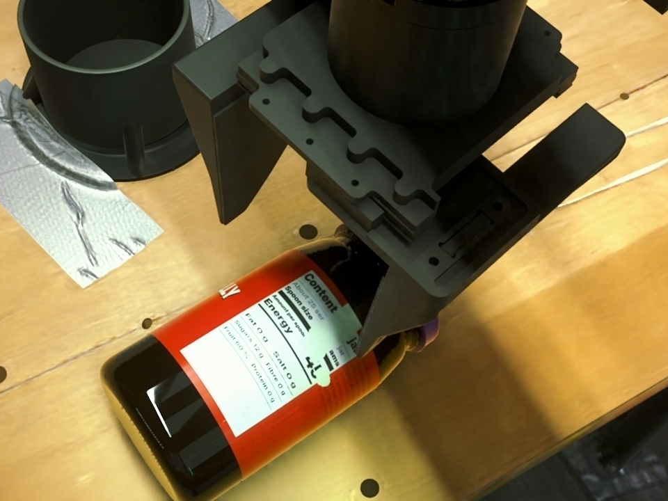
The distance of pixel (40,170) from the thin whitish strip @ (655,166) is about 32 cm.
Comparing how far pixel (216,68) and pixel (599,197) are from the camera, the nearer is pixel (216,68).
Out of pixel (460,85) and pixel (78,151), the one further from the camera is pixel (78,151).
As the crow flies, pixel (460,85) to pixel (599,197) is 25 cm.
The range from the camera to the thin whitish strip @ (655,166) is 54 cm.
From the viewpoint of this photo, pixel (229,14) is 57 cm away.
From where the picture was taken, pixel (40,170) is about 52 cm away.
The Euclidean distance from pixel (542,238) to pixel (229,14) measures 22 cm.
